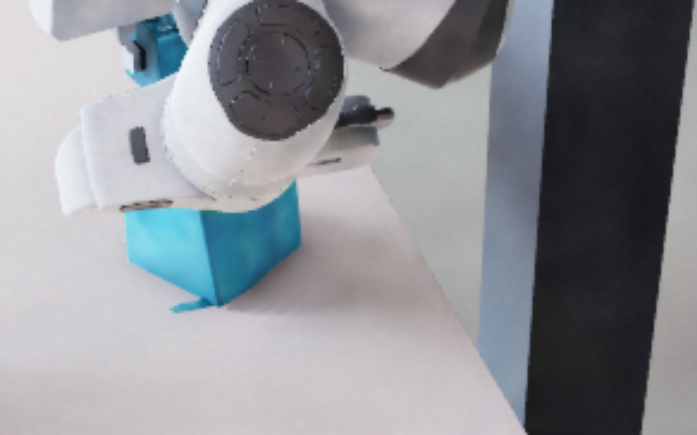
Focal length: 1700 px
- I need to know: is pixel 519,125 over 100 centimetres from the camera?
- yes
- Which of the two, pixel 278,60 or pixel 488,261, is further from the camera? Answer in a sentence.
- Depth comparison of pixel 278,60 and pixel 488,261: the farther is pixel 488,261.
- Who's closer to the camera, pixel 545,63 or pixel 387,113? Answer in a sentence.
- Comparing pixel 545,63 with pixel 387,113, the nearer to the camera is pixel 387,113.
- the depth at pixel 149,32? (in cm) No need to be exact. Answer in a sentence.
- The distance between the lens and pixel 149,32 is 119 centimetres.
